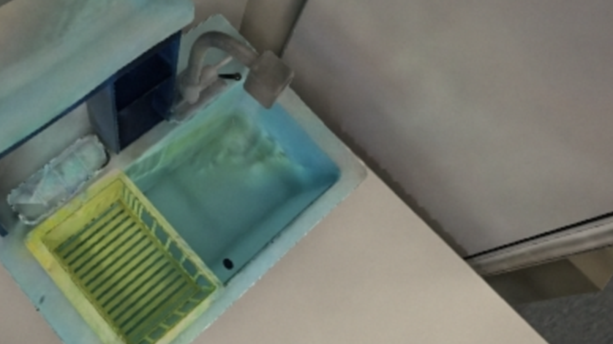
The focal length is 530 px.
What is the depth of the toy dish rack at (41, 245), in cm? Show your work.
Physical span ≈ 18.4 cm
Opposite edges: (66, 204), (180, 332)
Span in the image = √((180 − 66)² + (332 − 204)²) = 171 px
Distance from the camera = focal length × physical span ÷ span in the image = 530 × 18.4 ÷ 171 = 57.0 cm
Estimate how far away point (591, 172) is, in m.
0.568
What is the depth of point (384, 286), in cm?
72.4
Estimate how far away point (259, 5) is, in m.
0.834
